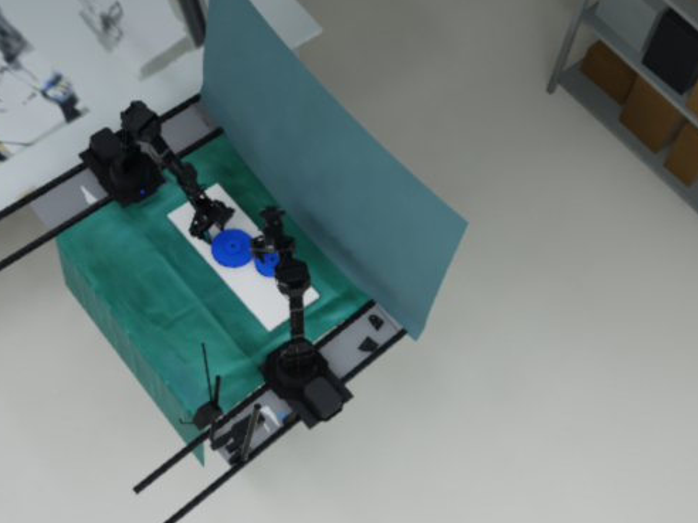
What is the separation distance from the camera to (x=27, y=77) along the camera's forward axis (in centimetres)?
479.5

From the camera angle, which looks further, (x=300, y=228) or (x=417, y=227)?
(x=300, y=228)

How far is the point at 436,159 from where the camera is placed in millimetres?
5600

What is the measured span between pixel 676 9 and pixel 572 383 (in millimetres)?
1490

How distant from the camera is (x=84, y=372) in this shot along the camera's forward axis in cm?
498.4

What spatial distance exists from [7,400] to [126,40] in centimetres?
143.1

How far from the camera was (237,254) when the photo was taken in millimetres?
4410

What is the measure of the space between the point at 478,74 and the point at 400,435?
1783 mm

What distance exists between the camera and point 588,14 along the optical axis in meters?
5.373

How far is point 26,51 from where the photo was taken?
15.914ft

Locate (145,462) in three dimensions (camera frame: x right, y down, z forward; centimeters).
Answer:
(-75.6, 74.8, 482.9)

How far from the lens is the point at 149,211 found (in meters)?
4.497

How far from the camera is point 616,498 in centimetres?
491.9

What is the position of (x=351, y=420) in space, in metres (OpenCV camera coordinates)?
(0.008, 0.608, 4.981)

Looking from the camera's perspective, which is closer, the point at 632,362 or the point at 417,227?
the point at 417,227

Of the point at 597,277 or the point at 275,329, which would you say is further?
the point at 597,277

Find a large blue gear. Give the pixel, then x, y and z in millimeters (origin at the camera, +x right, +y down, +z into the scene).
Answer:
(234, 250), at (-386, -38, 4406)

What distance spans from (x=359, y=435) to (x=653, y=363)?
4.038 feet
